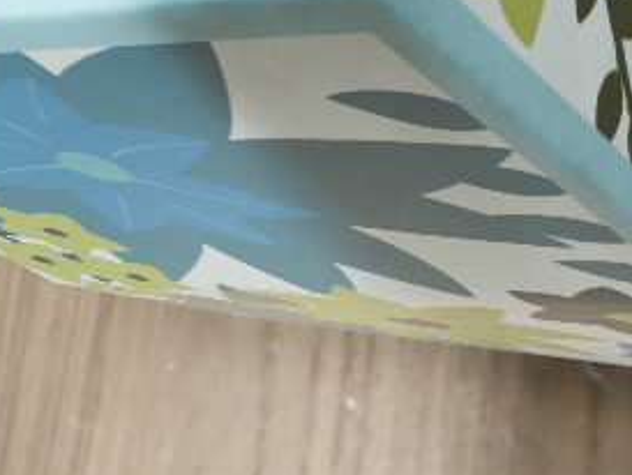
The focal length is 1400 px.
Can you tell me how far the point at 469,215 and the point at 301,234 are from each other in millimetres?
26

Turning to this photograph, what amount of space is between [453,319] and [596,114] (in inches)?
2.96

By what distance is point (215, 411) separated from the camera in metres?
0.255

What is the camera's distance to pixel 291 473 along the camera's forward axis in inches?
9.52

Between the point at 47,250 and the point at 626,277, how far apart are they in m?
0.083

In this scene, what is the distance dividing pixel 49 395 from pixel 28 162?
131 millimetres

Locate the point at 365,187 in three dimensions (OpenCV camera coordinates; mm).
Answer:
(5, -5, 137)

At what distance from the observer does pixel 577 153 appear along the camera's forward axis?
118mm

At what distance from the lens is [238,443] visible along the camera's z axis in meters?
0.250

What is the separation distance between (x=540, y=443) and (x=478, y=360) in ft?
0.060

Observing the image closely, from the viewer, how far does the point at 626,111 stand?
0.124m

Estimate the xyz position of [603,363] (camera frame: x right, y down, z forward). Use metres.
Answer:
(0.045, 0.020, 0.218)

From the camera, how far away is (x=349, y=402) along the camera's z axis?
24.0cm

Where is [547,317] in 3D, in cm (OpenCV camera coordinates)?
(2.9, 1.0, 17.6)

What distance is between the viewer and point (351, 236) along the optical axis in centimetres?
15.5

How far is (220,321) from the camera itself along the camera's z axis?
26.1 centimetres

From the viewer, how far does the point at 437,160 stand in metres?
0.124
